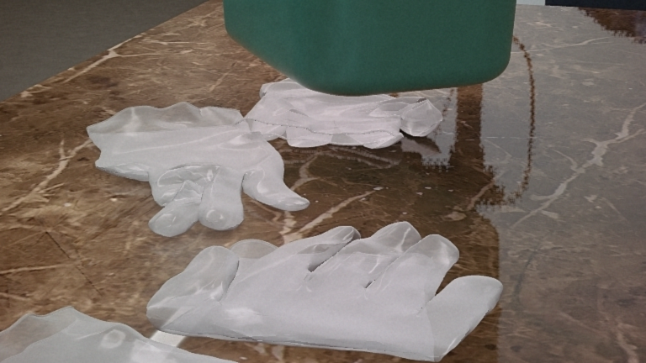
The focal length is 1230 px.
Input: Which is farther from the spot the photo was taken from, the surface at (81, 69) or the surface at (272, 211)? Answer in a sentence.
Output: The surface at (81, 69) is farther.
Input: Which is farther from the spot the photo was taken from, the white glove at (319, 297) or the surface at (164, 53)? Answer in a sentence.
Output: The surface at (164, 53) is farther.
Input: Which is farther from the spot the photo was taken from, the surface at (85, 302) or the surface at (546, 39)? Answer in a sentence.
Output: The surface at (546, 39) is farther.
Input: Give me the depth of the surface at (500, 274). I need it in cm. A rough figure will do. Answer in a sentence.
Output: It's about 64cm away.
Input: So how far is the surface at (617, 333) from the white glove at (319, 297) (cm)? A rough figure will do. Tell me briefly.
Output: Roughly 14cm in a straight line.
Input: The surface at (546, 39) and the surface at (500, 274): distance (cm)? A rough figure will do. Answer in a sentence.
Output: It's about 61cm.
Input: What is the distance between the camera and the surface at (617, 333) (cm)? A rough figure will do. Answer in a sentence.
Output: The depth is 57cm.
